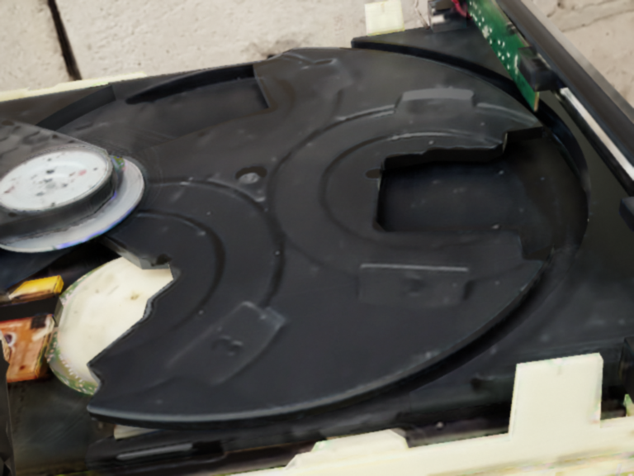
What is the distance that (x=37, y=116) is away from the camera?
0.37 meters

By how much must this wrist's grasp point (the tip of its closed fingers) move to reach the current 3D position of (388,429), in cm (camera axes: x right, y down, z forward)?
(1.4, 3.1, 12.1)

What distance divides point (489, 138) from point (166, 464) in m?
0.18

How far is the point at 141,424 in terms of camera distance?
0.21 metres

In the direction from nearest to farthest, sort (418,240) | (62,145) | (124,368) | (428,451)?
(428,451), (124,368), (418,240), (62,145)

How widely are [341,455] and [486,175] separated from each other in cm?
14.3

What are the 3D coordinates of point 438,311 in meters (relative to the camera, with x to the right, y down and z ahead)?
(0.037, 0.022, 0.227)

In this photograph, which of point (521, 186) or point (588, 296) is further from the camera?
point (521, 186)

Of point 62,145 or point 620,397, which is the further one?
point 62,145

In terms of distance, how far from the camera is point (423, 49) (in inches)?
14.85

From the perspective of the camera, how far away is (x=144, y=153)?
0.32 m

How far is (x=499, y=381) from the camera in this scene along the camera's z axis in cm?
20.7

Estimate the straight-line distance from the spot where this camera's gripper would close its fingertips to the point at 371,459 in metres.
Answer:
0.11

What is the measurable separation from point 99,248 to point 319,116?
111 millimetres

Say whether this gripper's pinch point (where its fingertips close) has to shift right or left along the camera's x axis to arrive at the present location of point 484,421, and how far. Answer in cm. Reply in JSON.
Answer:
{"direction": "right", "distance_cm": 4.1}

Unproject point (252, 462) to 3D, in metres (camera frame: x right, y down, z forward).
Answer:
(-0.018, 0.063, 0.210)

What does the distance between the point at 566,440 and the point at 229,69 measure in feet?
0.85

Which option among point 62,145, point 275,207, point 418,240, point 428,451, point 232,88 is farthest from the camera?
point 232,88

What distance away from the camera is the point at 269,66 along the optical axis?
1.240 ft

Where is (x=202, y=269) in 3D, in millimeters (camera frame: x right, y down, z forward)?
(-39, 11, 255)

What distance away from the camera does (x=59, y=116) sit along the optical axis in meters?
0.37

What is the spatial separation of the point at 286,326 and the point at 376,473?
0.169 feet

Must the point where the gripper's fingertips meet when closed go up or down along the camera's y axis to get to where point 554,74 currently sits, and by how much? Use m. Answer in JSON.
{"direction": "up", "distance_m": 0.084}

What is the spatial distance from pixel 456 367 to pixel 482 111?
136mm

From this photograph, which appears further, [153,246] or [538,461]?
[153,246]

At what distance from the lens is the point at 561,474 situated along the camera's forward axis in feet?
0.69

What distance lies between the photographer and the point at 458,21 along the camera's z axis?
0.39m
